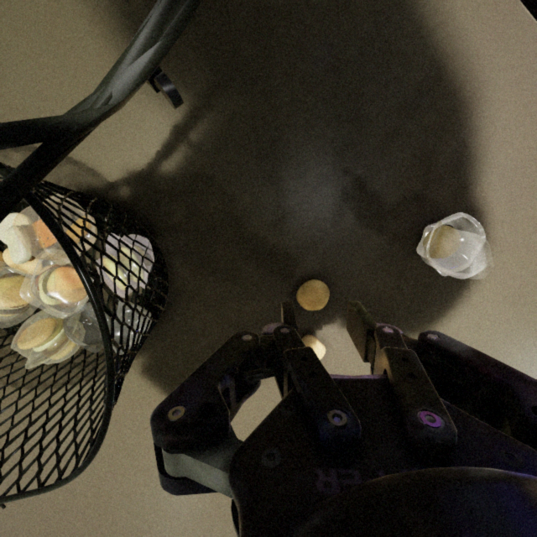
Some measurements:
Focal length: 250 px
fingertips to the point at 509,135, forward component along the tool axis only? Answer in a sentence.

The along-axis distance from the fingertips to the point at 509,135 works out to 1.1 inches.

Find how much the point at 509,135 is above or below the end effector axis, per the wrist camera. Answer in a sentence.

To bring the jaws onto the point at 509,135 vertically in the wrist view, the gripper should travel 4.6 inches up.

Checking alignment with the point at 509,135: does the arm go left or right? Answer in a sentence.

The lateral correction needed for the point at 509,135 is to the right.

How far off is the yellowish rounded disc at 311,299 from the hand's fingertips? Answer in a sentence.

Distance from the claw tips to the yellowish rounded disc at 311,299 is estimated at 0.7 inches.

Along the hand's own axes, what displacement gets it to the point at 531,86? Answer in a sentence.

In the end effector's own frame, reaching the point at 531,86 takes a move of 5.1 inches right, 5.7 inches up and 1.1 inches forward.

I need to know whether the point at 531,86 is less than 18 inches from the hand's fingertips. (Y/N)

Y

